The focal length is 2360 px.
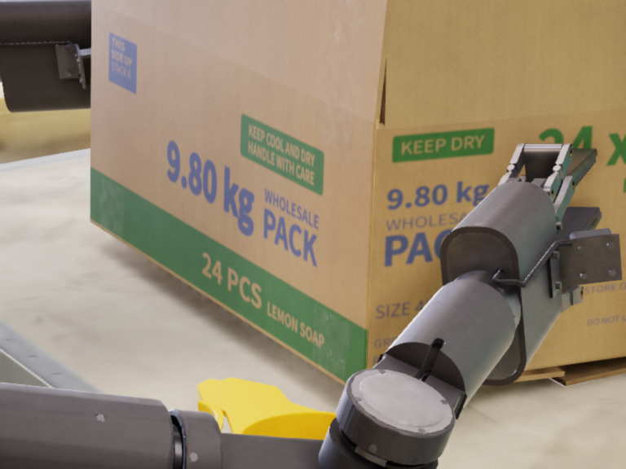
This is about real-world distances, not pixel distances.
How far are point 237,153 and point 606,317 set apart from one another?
0.26 m

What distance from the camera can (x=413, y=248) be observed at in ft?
4.62

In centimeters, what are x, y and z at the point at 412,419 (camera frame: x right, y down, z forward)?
(4.7, 8.8, 112.0)

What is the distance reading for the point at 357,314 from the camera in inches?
55.74

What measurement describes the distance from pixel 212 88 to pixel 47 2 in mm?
325

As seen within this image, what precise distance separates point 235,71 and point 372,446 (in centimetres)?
47.2

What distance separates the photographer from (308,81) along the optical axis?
4.742 feet

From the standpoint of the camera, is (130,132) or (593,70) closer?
(593,70)

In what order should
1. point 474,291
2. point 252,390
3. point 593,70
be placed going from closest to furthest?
point 474,291 → point 252,390 → point 593,70

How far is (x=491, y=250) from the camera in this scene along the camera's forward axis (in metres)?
1.25

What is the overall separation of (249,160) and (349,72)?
151 millimetres

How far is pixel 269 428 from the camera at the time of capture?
1299mm

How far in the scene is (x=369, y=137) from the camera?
1.38 meters

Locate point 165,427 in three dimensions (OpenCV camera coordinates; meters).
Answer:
(-0.069, 0.090, 1.094)

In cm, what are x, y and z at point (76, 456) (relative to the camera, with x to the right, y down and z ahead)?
(-10.8, 10.1, 107.2)

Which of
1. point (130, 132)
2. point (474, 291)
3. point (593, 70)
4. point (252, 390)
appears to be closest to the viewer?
point (474, 291)

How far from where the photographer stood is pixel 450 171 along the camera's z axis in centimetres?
140.6

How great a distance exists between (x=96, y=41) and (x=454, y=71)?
43.2 centimetres

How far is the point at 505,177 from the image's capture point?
4.399 ft

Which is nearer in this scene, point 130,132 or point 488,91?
point 488,91

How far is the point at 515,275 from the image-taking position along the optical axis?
1.25 meters

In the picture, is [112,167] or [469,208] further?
[112,167]

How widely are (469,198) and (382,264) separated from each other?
6.8 cm
